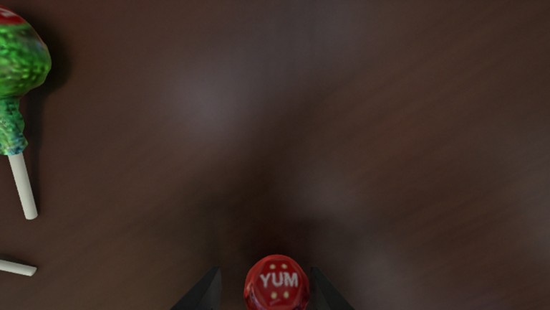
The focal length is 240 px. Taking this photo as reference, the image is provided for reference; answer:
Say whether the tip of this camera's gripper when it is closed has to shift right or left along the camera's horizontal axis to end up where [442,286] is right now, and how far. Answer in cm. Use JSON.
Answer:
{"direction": "right", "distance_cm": 8.5}

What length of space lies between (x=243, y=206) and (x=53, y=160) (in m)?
0.076

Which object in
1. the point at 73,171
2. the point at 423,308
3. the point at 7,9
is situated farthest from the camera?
the point at 423,308

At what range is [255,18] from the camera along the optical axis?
3.05 inches

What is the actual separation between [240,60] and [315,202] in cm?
6.2

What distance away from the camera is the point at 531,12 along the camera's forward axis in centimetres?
7.7

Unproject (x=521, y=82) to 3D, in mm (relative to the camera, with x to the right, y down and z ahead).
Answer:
(86, -25, 84)

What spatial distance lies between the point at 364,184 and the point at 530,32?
0.072m

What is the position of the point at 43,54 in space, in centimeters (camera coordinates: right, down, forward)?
(-6.8, -3.0, 7.2)

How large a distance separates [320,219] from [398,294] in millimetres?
60

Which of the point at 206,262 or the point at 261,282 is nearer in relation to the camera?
the point at 261,282

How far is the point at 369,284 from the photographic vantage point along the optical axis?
11.6 cm

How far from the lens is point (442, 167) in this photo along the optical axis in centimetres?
9.5

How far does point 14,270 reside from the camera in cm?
10.8

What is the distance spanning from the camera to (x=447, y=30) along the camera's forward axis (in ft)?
0.258

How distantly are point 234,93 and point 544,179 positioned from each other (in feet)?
0.415

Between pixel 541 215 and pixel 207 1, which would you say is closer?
pixel 207 1

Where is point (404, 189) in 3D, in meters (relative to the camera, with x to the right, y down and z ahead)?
(0.053, 0.014, 0.099)

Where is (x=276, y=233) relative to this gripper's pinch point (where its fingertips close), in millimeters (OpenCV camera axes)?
(5, -18, 3)

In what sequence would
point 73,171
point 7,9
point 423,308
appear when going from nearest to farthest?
point 7,9
point 73,171
point 423,308

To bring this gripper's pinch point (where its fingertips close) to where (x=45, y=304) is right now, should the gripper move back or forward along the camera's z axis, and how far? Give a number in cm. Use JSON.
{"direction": "forward", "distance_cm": 1.8}

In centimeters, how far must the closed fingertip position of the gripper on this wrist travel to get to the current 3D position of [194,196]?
4.6

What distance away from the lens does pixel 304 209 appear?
4.01 inches

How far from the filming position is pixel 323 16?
0.253 ft

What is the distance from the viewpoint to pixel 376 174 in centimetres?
9.6

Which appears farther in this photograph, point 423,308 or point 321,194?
point 423,308

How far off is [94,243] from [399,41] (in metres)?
0.146
